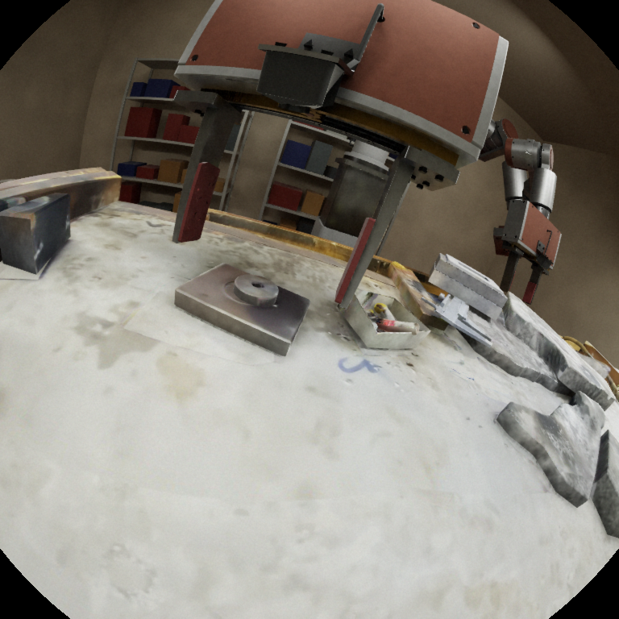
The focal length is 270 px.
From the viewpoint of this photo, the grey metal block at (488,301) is 25 centimeters away.
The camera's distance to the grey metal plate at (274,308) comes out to 14 centimeters.
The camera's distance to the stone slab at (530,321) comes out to 25 centimeters.
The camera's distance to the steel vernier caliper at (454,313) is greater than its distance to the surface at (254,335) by 10 centimeters.
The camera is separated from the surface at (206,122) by 10 centimeters.
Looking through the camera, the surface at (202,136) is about 11 centimeters away.
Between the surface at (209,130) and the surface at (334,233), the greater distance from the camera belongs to the surface at (334,233).
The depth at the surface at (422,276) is 61 centimeters.
